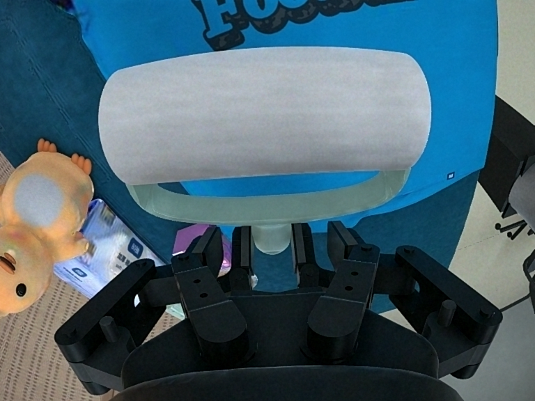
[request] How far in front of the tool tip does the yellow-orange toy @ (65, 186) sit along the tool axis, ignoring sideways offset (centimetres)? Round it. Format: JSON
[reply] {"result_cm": 11}
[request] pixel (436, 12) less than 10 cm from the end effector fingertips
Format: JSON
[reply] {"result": false}
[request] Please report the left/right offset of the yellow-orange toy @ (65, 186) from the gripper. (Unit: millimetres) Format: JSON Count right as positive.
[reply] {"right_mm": -252}
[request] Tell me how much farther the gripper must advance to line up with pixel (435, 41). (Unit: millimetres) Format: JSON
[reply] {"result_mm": 103}
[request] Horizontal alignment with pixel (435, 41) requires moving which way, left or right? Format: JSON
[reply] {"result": "right"}
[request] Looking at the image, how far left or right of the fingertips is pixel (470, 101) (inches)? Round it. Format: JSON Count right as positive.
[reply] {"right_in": 10}
